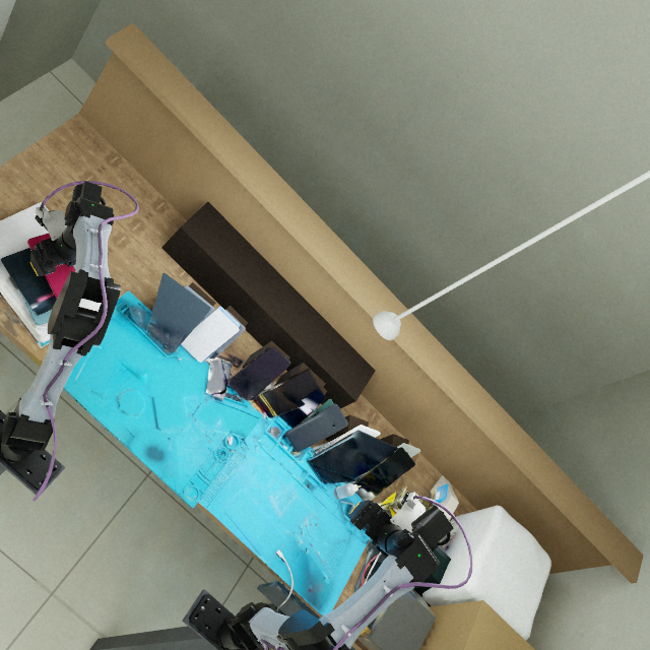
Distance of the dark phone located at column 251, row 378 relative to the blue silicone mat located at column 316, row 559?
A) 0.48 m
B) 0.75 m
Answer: A
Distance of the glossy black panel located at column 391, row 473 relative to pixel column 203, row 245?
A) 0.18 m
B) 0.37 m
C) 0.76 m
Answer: C
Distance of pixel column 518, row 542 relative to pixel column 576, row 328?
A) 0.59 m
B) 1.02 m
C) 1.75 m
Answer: B
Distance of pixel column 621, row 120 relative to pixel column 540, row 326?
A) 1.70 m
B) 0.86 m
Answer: B
